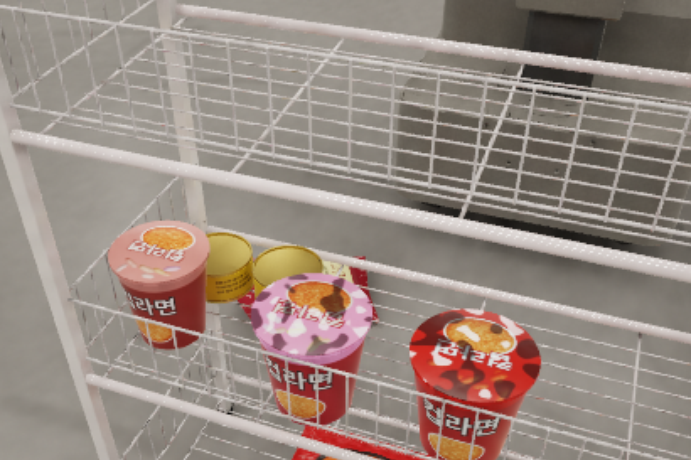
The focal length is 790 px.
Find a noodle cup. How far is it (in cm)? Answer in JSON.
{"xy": [177, 287], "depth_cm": 73.8}
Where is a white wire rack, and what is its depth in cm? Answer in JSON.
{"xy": [22, 174], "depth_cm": 61.4}
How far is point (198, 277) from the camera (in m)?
0.752
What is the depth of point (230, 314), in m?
1.319
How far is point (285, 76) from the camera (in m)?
1.995
